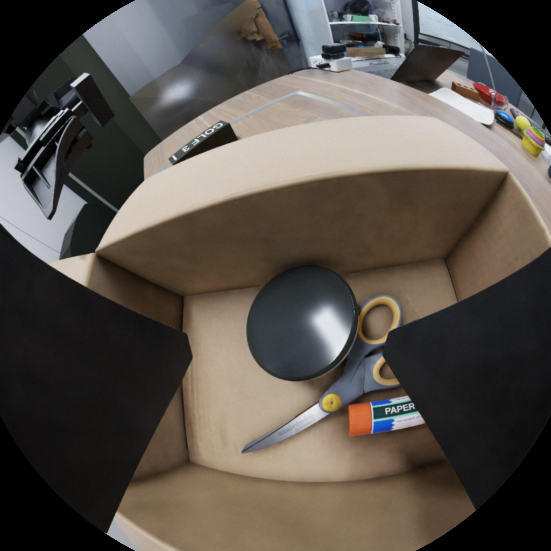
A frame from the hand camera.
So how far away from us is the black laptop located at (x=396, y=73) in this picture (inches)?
About 14.5in
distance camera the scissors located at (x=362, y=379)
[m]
About 0.145m
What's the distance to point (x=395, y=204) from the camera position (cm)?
About 10.5cm
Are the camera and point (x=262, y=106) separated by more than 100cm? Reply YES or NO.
NO
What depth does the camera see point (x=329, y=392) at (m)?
About 0.151m
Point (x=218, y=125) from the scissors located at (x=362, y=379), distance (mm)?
About 464mm
